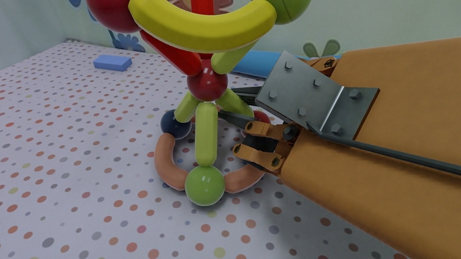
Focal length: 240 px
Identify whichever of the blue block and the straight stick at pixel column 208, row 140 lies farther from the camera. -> That's the blue block.
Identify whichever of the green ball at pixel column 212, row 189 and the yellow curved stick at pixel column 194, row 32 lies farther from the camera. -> That's the green ball.
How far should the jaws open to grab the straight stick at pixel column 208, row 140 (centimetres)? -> Around 1.8 cm, I'd say.
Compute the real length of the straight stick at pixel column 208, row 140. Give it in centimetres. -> close to 5.3 cm
